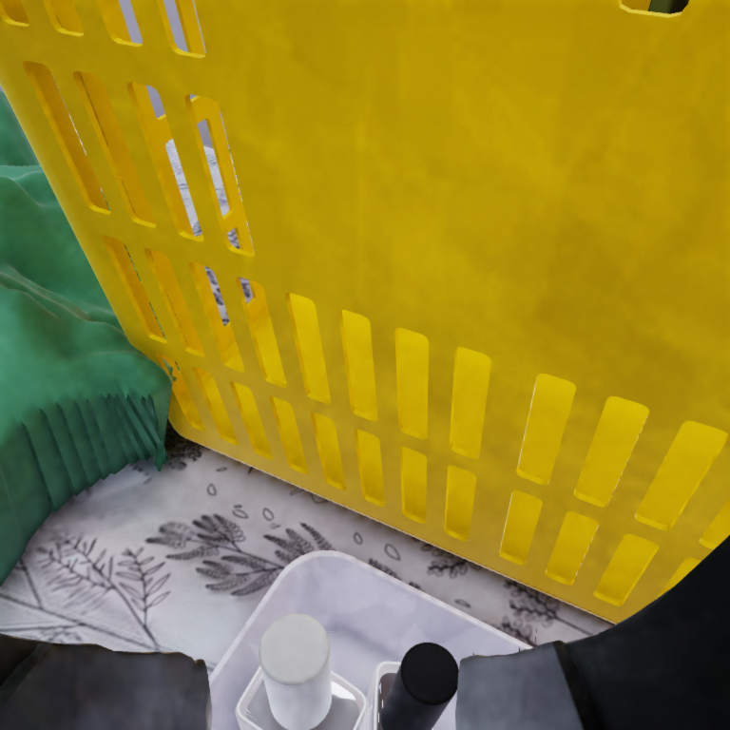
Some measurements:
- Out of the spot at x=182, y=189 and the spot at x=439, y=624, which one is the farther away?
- The spot at x=182, y=189.
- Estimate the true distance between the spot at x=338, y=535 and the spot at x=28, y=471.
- Approx. 105 mm.
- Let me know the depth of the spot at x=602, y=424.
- Approx. 257 mm.
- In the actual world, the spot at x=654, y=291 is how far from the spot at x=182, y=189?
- Approx. 353 mm.
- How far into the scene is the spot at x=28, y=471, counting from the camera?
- Approx. 203 mm.
